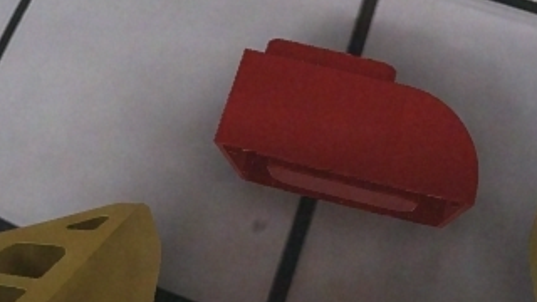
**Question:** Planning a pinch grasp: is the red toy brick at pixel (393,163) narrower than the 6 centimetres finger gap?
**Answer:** yep

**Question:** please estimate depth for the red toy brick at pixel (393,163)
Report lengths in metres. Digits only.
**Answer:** 0.095

